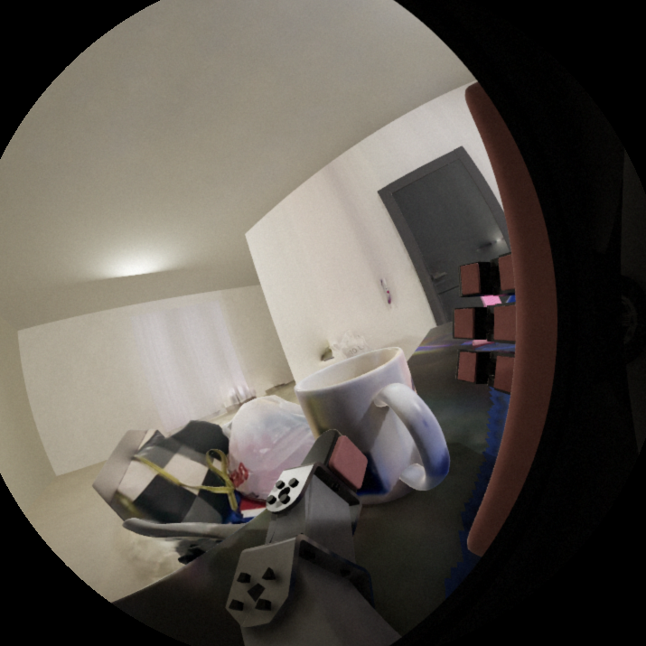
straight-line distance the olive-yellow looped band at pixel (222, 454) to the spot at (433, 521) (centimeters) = 85.9
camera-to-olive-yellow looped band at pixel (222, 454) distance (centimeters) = 75.0
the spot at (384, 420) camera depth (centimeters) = 14.0
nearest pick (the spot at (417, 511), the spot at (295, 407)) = spot at (417, 511)
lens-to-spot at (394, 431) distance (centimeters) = 14.0
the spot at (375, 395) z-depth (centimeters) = 14.0
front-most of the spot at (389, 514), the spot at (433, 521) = spot at (433, 521)
